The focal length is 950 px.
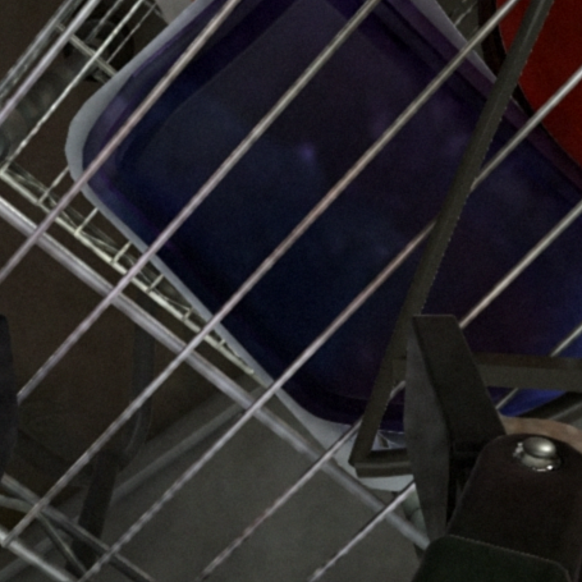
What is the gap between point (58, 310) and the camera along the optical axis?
1339 millimetres

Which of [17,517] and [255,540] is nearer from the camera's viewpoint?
[255,540]

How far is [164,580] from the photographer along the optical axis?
3.585 ft

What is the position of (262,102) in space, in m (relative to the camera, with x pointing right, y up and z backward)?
(-0.013, 0.090, -0.454)

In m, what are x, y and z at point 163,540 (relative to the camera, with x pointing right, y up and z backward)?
(-0.157, -0.305, -1.173)

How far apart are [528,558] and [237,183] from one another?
395mm

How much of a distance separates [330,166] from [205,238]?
0.235 feet

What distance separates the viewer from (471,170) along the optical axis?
10.99 inches

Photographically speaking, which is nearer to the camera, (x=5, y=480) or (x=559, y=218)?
(x=5, y=480)

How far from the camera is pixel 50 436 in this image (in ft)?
4.610

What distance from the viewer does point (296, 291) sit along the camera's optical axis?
1.600ft

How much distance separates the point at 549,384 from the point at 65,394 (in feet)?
3.827

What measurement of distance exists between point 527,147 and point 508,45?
0.051 metres

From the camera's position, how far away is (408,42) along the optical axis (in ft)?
1.506

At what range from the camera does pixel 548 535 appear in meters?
0.090

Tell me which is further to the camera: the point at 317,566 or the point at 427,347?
the point at 317,566

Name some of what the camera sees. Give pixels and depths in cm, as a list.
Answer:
- gray clothes hanger (440, 235): 28.5 cm
- wire rack (88, 39): 98.9 cm

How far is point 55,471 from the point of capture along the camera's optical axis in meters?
1.126
